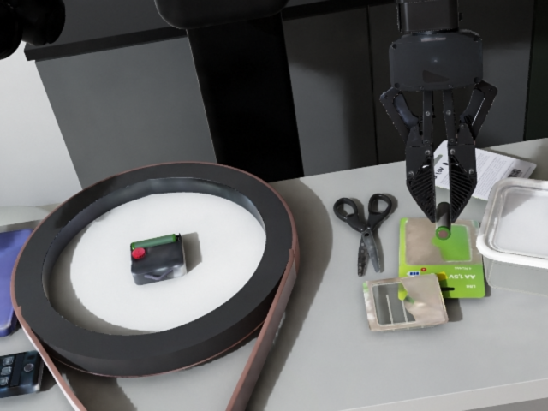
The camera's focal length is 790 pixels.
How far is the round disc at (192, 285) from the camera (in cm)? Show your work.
Real size ~ 30.1 cm
Opposite edges: (10, 285), (293, 285)
Size in pixels = 293 - 10 = 283 px
Distance = focal length * real size / size in pixels = 790 * 30.1 / 283 = 84.0 cm
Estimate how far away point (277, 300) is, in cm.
77.3
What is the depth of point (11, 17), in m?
1.040
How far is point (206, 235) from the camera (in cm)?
88.9
